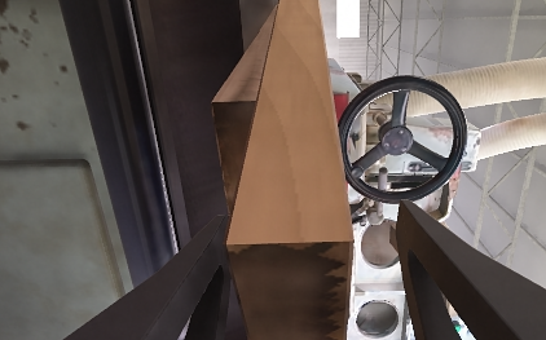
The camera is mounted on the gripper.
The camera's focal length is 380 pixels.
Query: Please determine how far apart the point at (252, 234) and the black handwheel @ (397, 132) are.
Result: roughly 60.6 centimetres
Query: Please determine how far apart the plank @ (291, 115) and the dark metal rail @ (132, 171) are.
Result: roughly 13.1 centimetres
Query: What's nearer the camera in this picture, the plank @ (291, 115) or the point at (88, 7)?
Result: the plank @ (291, 115)
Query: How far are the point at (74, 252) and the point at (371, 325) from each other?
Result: roughly 94.1 centimetres
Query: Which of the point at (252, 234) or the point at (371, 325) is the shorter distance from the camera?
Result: the point at (252, 234)
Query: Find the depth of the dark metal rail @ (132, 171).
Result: roughly 20.3 centimetres
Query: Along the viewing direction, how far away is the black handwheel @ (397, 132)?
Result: roughly 62.3 centimetres
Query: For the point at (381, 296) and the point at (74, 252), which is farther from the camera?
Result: the point at (381, 296)
